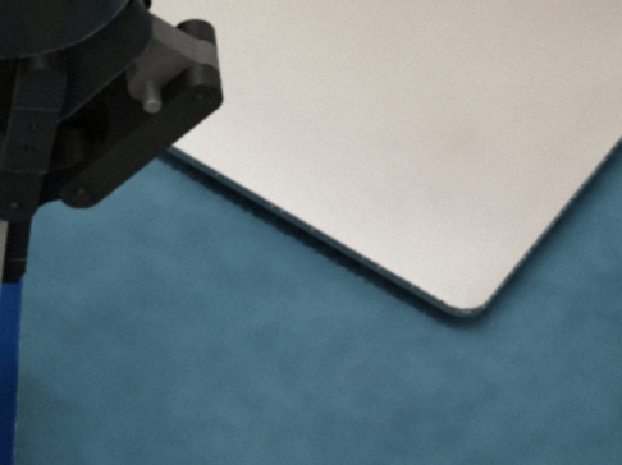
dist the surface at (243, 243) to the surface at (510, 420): 11 centimetres
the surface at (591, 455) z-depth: 93 centimetres
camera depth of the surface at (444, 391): 94 centimetres
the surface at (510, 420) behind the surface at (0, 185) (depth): 17 centimetres
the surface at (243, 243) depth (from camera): 97 centimetres
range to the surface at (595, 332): 96 centimetres
